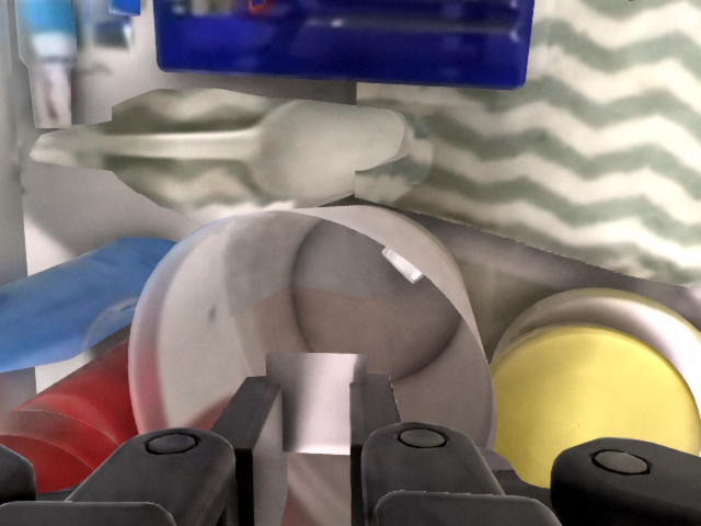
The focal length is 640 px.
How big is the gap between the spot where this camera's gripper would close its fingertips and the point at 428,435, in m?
0.05

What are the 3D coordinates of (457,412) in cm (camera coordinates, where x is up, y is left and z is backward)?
(-4.2, -3.0, -17.7)

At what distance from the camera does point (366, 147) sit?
216 mm

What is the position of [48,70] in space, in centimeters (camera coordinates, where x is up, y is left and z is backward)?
(6.8, 10.7, -22.5)

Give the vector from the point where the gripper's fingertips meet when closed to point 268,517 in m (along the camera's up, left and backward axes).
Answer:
(-0.005, 0.006, 0.023)

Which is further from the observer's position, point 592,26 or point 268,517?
point 592,26

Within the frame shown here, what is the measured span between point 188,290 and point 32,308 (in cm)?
8.4

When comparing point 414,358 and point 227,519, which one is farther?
point 414,358

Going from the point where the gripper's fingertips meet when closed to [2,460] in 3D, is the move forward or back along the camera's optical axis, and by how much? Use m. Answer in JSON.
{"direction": "back", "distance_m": 0.050}

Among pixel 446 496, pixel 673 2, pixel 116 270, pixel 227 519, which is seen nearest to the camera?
pixel 446 496

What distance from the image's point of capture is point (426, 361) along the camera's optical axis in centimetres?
23.4

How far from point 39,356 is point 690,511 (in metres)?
0.21

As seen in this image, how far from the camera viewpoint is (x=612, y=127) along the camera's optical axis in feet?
0.66

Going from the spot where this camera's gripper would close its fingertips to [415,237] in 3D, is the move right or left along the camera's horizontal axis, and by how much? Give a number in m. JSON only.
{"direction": "right", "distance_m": 0.024}

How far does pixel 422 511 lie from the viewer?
3.9 cm

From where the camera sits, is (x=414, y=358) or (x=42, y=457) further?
(x=414, y=358)

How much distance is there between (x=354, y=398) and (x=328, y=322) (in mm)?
146

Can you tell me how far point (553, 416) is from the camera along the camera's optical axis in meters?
0.21

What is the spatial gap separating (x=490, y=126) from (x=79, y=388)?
149 millimetres

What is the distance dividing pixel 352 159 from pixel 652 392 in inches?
4.82

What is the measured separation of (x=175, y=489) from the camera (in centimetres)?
5.3

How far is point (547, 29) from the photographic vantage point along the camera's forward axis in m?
0.20

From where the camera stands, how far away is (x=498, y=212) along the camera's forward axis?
0.21 meters

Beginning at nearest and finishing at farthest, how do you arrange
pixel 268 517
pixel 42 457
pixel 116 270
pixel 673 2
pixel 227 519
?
pixel 227 519, pixel 268 517, pixel 42 457, pixel 673 2, pixel 116 270

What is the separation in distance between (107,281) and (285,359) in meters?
0.14

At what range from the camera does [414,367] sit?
236 mm

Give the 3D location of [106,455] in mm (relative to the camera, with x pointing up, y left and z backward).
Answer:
(-46, 58, -151)
